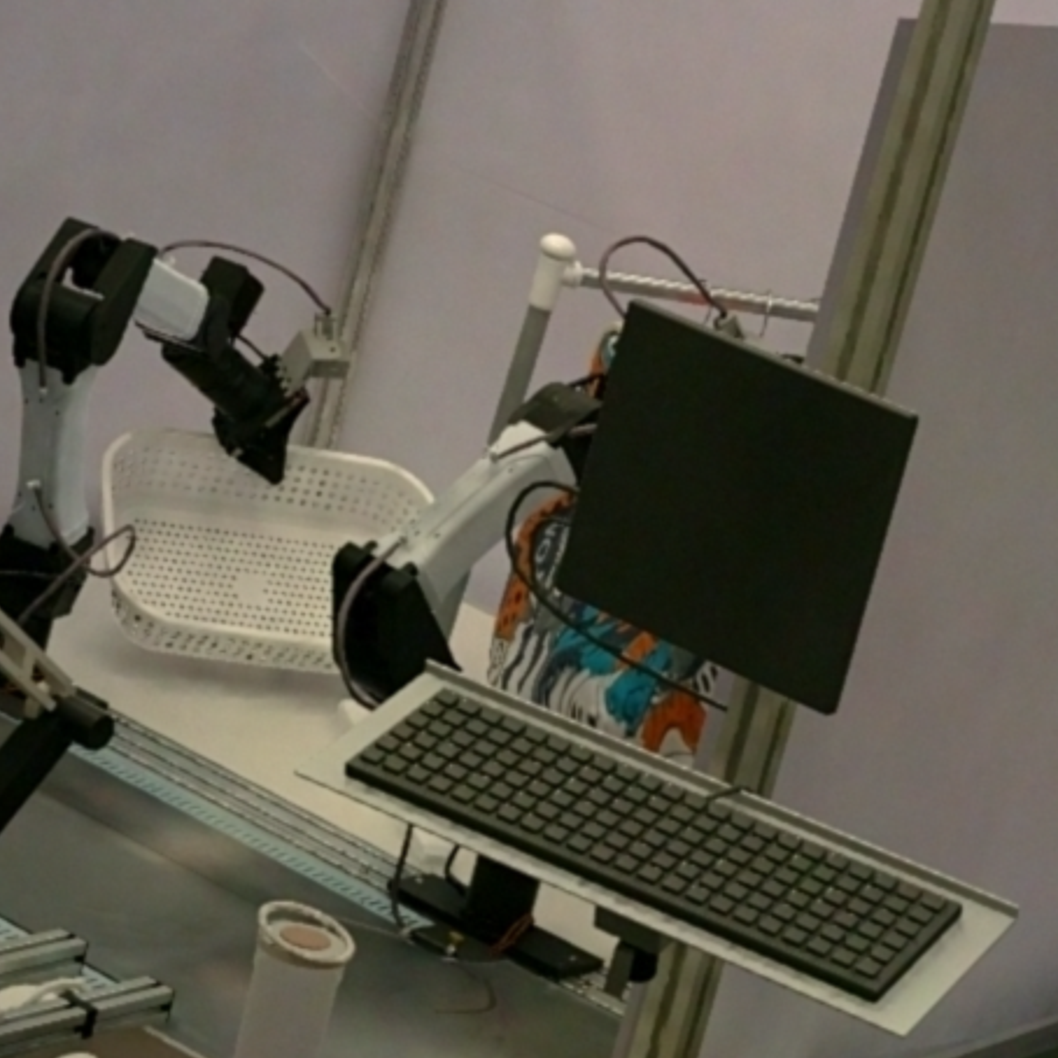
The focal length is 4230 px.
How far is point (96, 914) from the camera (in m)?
3.552
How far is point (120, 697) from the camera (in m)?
4.102
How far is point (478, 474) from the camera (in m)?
3.547
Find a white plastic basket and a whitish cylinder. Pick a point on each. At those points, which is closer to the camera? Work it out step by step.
White plastic basket: pixel (131, 616), depth ≈ 416.4 cm
Whitish cylinder: pixel (308, 956), depth ≈ 313.5 cm
Compare the depths: 313.5 < 416.4
Answer: whitish cylinder
